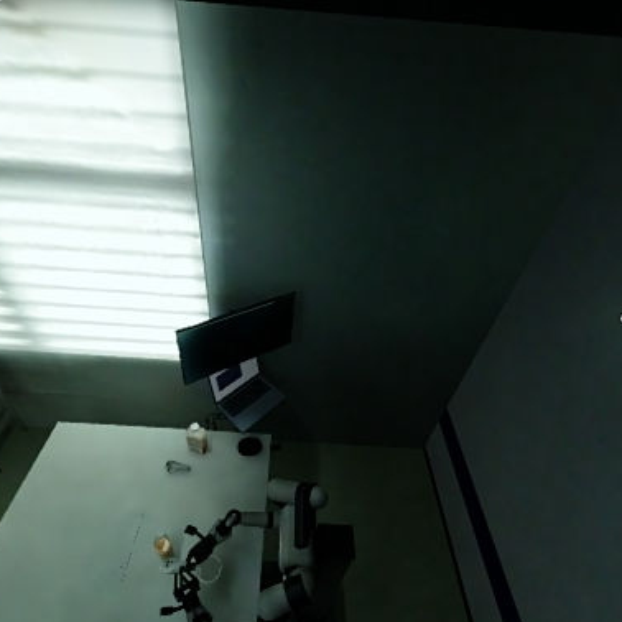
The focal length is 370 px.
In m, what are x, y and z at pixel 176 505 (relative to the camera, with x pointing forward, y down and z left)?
(1.681, 1.035, 0.665)

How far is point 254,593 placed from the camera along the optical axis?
1438mm

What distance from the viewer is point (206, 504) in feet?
5.591

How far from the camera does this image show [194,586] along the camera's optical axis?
125.1 cm

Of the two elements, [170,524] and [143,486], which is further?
[143,486]

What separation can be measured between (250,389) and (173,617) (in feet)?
3.597

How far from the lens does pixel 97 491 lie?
1.691 meters

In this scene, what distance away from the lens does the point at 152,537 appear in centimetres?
155.8

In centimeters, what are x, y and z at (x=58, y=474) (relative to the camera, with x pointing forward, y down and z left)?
(173.2, 91.9, 129.4)

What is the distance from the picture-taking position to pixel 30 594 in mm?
1334

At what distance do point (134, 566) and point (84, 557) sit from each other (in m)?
0.226

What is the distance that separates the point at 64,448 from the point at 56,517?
0.372m

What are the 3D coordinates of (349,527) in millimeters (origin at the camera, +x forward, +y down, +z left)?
(1286, 852, -131)

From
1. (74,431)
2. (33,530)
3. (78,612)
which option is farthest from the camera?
(74,431)

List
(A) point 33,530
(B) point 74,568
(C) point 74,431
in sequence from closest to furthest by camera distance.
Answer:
1. (B) point 74,568
2. (A) point 33,530
3. (C) point 74,431

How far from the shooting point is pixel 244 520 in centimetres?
148.3

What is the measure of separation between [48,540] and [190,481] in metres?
0.640

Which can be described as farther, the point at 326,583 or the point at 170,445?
the point at 170,445

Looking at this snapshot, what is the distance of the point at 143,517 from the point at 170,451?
1.136ft

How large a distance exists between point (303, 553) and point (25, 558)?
4.191 ft

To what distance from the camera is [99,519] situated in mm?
1591

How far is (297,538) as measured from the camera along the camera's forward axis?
3.496 ft
